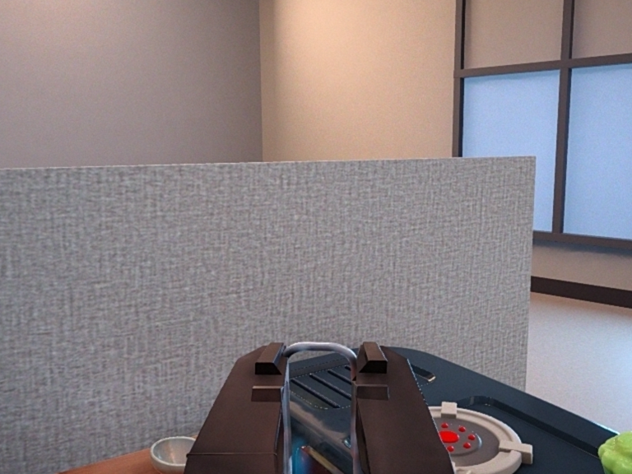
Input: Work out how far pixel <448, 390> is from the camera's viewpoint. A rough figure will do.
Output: Pixel <448, 390> sits about 0.42 m away.
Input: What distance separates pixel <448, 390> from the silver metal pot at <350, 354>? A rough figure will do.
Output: I get 0.31 m.
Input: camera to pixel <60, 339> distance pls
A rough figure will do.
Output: It's 0.40 m away.
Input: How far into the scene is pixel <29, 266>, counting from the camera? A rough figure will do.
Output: The camera is 0.39 m from pixel <29, 266>.
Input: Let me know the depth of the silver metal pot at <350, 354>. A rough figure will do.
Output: The depth is 0.13 m.
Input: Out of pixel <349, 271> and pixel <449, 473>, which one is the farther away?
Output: The farther one is pixel <349, 271>.
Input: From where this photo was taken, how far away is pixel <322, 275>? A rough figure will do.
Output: I'd say 0.50 m.
